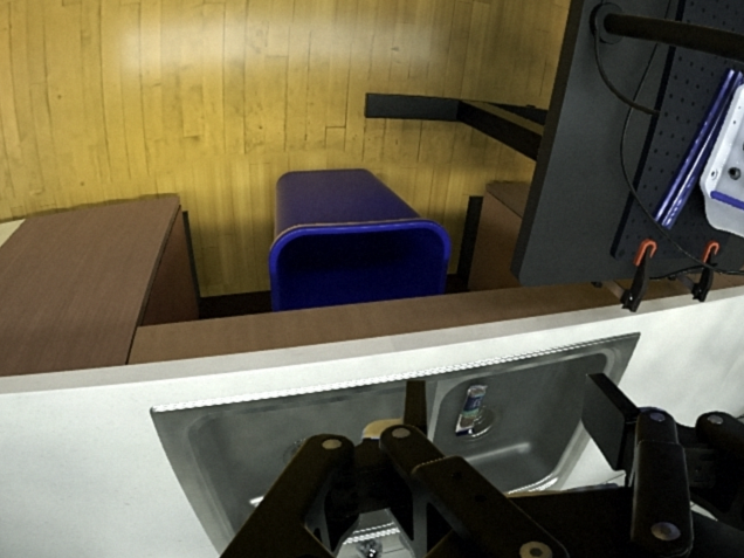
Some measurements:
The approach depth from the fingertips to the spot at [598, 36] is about 11.1 inches.
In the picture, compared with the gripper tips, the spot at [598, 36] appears higher.
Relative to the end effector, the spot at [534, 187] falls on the right.
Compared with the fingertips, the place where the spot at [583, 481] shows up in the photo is lower.
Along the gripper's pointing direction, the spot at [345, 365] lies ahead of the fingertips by 15.2 inches.
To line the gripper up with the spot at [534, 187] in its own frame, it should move 4.0 inches to the right and 3.6 inches up.
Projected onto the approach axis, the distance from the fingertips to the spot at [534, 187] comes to 14.5 inches.
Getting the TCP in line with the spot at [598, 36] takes 6.0 inches to the right and 10.1 inches up.
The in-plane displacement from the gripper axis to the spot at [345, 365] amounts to 5.1 inches to the left and 5.4 inches down.
